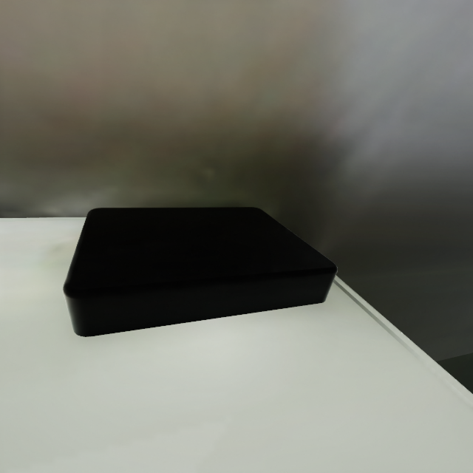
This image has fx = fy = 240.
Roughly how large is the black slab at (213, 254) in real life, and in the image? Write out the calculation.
Real size ≈ 15.9 cm
Opposite edges: (66, 276), (305, 241)
Apparent size = √((305 − 66)² + (276 − 241)²) = 242 px
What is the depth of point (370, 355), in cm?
14.4
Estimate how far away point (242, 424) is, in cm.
10.4
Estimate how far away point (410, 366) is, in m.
0.141
